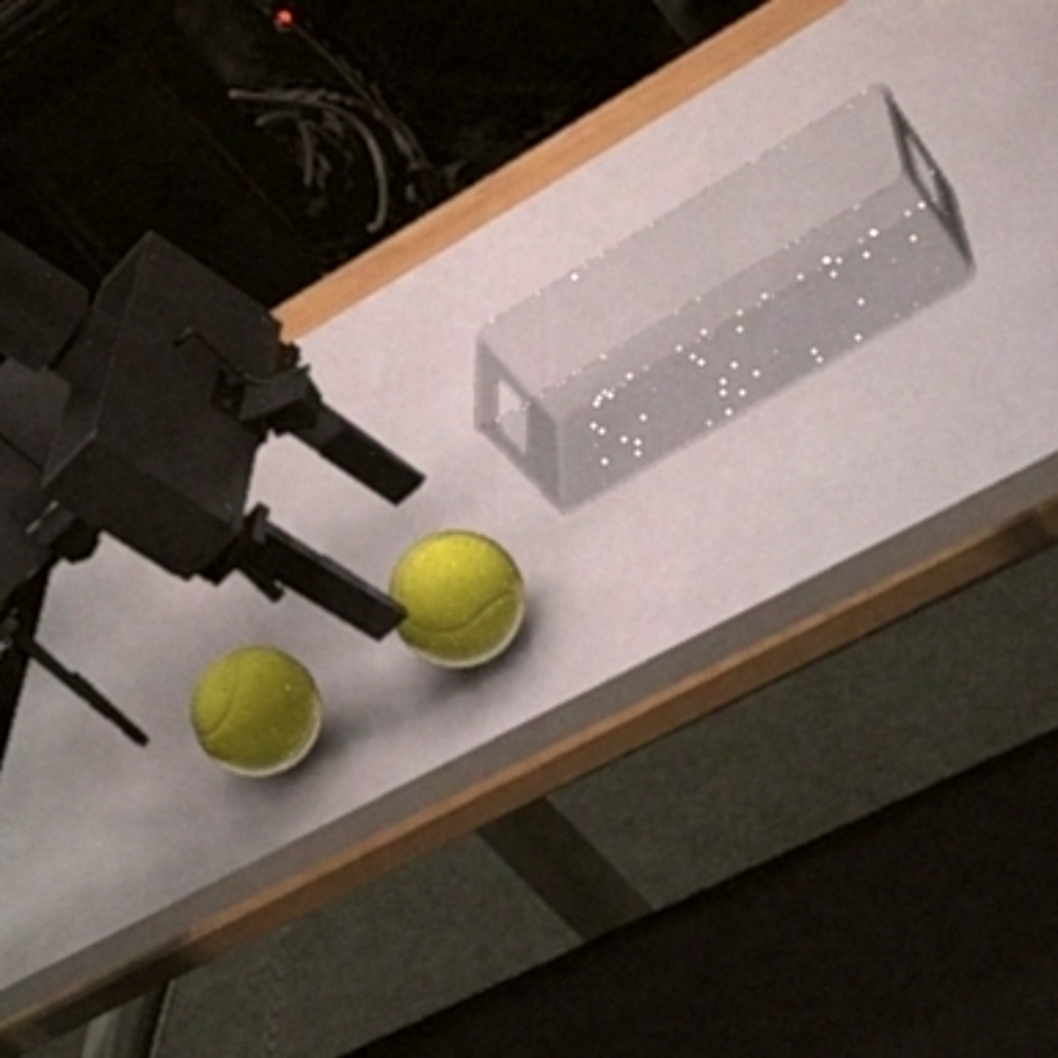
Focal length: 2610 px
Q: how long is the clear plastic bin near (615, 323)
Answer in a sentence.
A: Tip to tip, the clear plastic bin near (615, 323) measures about 0.27 m.
